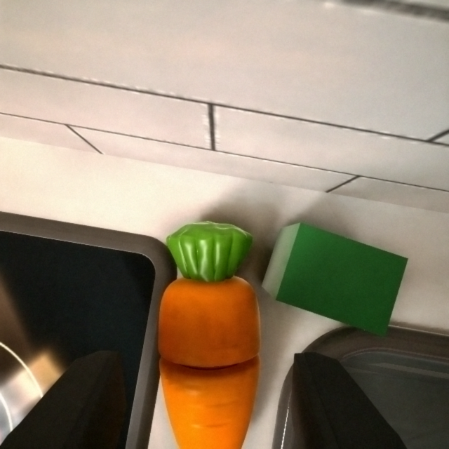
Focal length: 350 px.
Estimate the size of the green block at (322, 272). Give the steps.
Real span ≈ 4.6 cm
Opposite edges: (271, 255), (396, 297)
Span in pixels = sqrt((396 - 271)^2 + (297 - 255)^2) = 132 px
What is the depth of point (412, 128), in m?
0.07
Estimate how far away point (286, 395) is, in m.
0.14
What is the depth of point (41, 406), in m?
0.08
